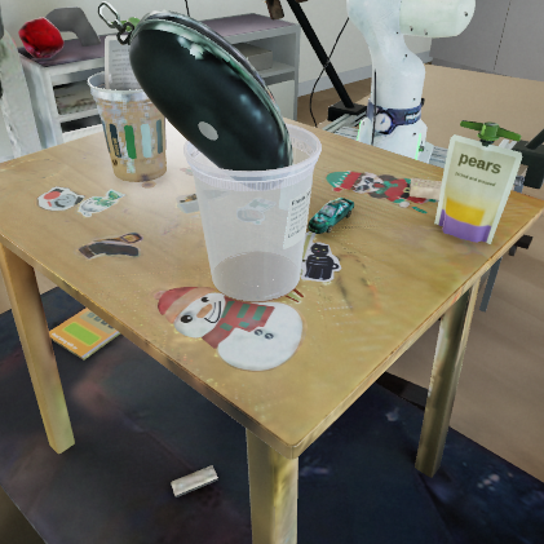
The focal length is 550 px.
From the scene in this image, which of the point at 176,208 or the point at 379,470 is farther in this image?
the point at 379,470

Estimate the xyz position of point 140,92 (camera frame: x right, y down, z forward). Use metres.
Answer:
(-0.155, -0.211, 0.648)

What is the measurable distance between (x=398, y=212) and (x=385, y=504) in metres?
0.54

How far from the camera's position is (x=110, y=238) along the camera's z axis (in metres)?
0.61

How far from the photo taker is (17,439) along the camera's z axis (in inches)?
40.50

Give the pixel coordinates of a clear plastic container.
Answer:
(242,253)

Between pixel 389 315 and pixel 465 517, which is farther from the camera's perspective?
pixel 465 517

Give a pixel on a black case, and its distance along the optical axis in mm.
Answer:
(222, 123), 411 mm

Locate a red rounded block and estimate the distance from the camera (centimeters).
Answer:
(45, 36), 236.4 centimeters

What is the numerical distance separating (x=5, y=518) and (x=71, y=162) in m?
1.00

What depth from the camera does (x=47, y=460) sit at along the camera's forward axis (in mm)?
993

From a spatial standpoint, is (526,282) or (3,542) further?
(526,282)

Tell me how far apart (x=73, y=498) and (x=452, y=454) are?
0.68 m

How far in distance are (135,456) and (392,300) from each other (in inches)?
26.63

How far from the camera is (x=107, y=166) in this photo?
0.76 m

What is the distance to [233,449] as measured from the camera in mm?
1021

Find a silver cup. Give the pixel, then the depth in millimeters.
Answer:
[122,128], 675 millimeters

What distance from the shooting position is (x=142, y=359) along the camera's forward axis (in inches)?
47.58

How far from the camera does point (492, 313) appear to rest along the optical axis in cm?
199.6

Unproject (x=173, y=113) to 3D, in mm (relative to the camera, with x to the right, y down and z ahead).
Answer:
(-74, -120, 417)

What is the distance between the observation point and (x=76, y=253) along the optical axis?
583 mm
